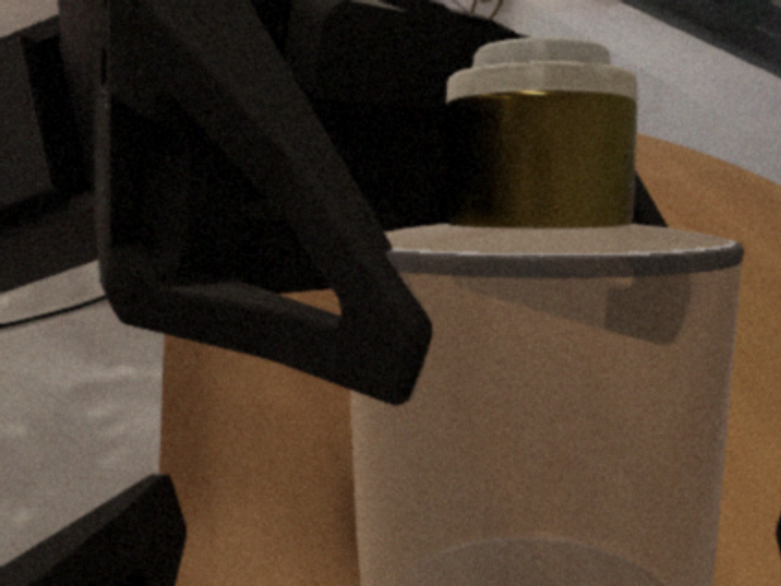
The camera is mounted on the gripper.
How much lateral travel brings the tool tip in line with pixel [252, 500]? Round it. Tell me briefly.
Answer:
Roughly 3 in left.
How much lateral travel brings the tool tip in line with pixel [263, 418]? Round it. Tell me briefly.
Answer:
Roughly 4 in left.
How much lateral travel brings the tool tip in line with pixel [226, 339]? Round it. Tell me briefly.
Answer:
Roughly 2 in left.
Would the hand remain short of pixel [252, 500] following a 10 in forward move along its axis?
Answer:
No
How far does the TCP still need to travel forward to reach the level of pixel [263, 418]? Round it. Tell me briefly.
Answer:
Roughly 6 in ahead of the tips.
